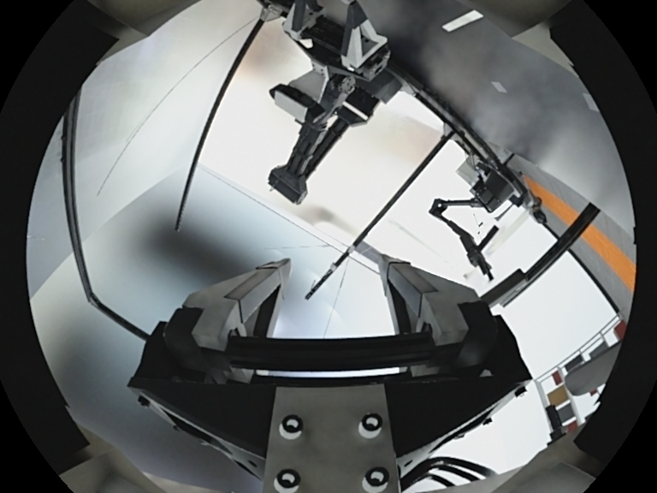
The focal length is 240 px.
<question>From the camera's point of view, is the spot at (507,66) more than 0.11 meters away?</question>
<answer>yes</answer>
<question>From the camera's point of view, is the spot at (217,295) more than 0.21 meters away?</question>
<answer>no</answer>
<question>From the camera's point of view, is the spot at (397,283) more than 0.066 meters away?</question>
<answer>yes</answer>
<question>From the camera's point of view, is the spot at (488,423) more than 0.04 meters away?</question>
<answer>yes</answer>
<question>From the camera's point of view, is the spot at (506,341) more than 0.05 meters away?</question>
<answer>yes</answer>
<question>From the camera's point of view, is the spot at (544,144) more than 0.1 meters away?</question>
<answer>yes</answer>
